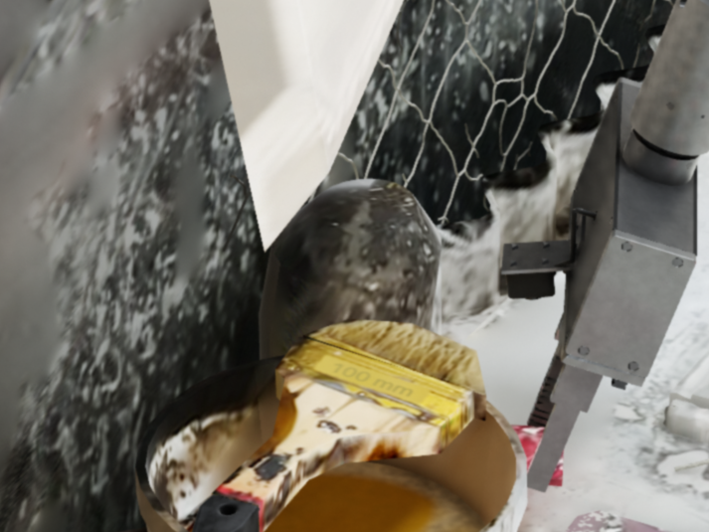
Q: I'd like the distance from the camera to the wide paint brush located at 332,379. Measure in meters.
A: 1.79 m
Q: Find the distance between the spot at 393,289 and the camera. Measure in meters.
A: 1.86 m
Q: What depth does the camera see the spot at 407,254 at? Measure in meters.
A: 1.86 m
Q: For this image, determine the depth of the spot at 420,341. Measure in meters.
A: 1.82 m
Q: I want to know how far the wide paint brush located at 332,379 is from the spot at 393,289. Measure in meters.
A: 0.08 m
